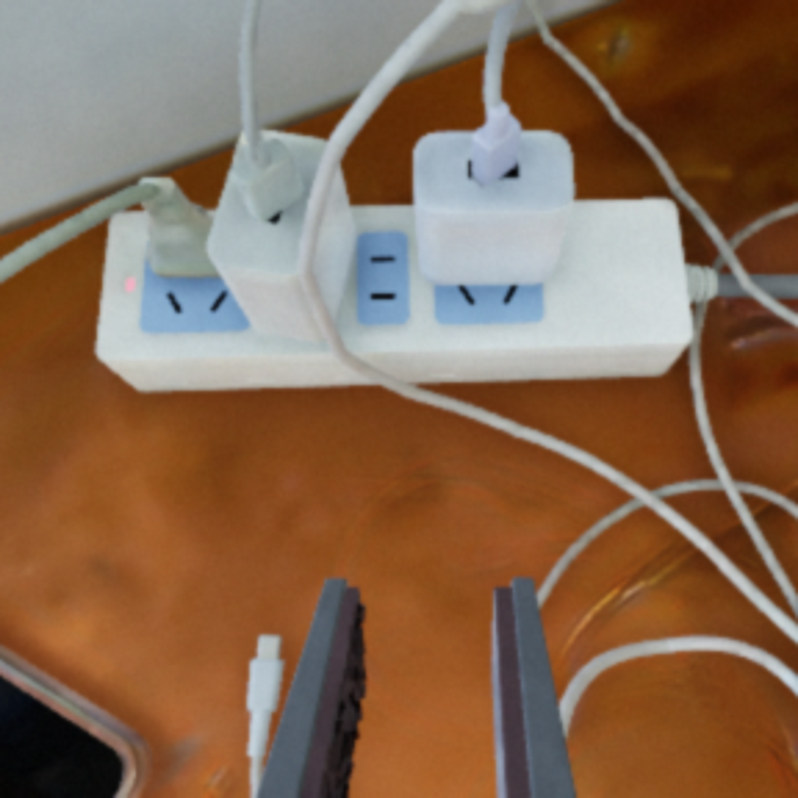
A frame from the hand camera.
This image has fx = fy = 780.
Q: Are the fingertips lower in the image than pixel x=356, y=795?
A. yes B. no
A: B
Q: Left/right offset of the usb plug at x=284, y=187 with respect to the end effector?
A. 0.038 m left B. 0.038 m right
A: A
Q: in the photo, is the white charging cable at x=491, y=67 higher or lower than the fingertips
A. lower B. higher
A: B
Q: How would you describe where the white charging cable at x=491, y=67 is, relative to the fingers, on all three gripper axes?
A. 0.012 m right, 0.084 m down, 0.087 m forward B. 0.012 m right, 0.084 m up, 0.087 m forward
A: B
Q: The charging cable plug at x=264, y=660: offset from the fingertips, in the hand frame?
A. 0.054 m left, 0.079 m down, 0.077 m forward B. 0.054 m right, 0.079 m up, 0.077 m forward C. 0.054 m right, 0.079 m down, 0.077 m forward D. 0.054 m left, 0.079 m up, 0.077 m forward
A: A
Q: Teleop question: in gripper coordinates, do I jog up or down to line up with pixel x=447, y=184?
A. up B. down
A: A
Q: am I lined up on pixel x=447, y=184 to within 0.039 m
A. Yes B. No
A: B
